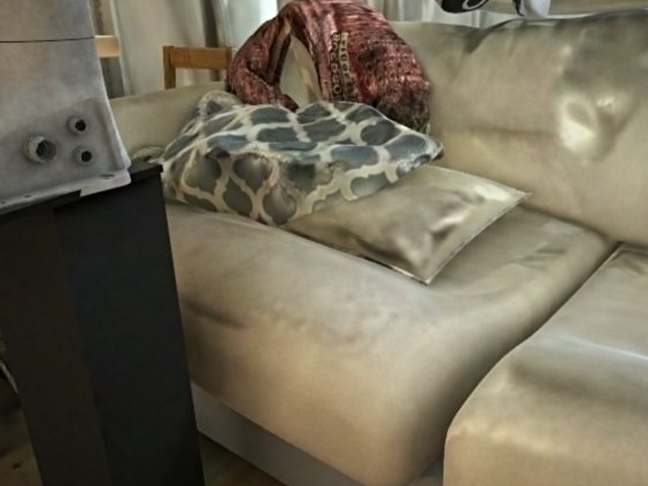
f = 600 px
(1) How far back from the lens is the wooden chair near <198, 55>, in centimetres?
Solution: 196.3 centimetres
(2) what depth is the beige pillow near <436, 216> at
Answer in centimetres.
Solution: 98.1 centimetres
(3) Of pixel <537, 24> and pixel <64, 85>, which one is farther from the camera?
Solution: Pixel <537, 24>
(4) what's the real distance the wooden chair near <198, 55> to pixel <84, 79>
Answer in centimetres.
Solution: 143.1 centimetres
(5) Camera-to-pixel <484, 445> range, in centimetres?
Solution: 62.2 centimetres
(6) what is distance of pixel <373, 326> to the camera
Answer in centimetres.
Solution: 76.9 centimetres
